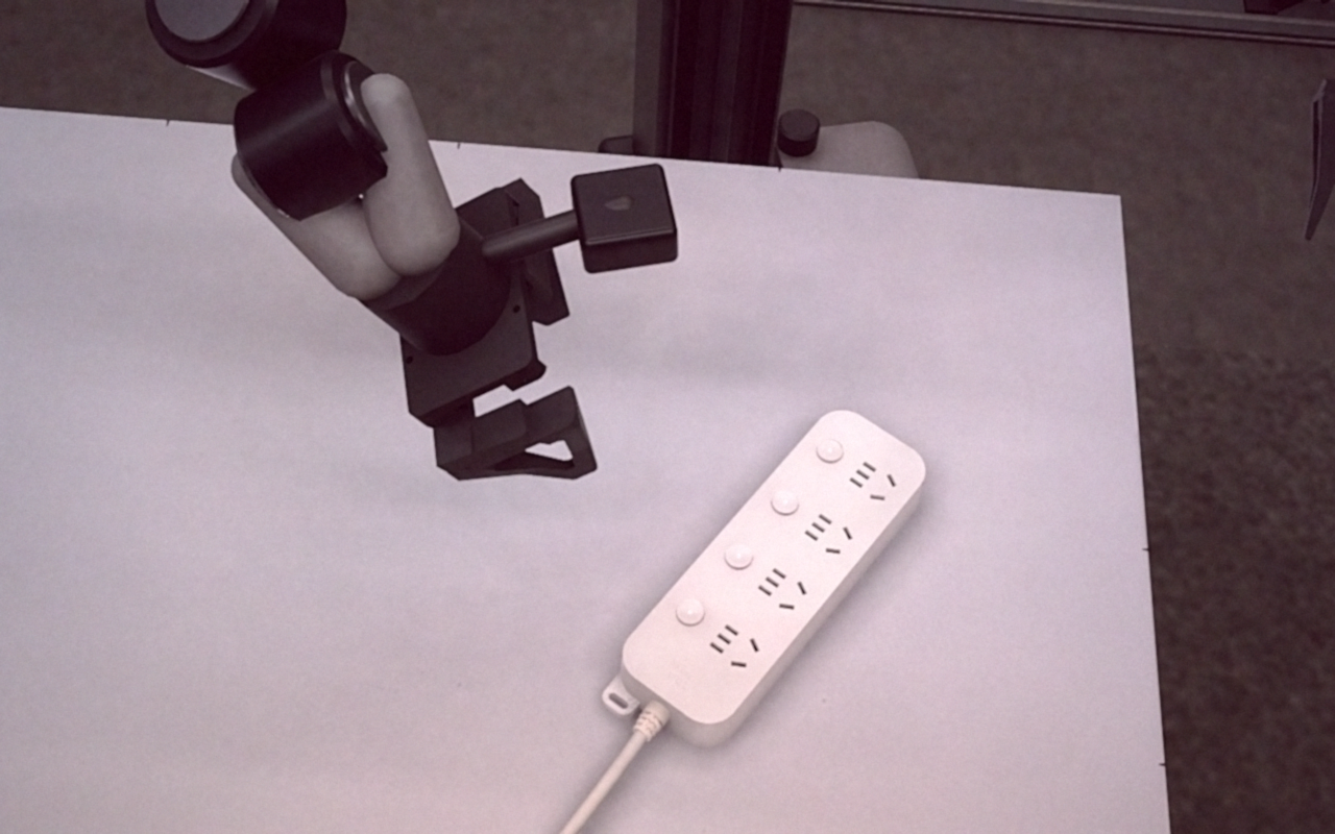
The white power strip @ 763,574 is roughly 7 cm across.
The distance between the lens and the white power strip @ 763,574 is 98 cm.
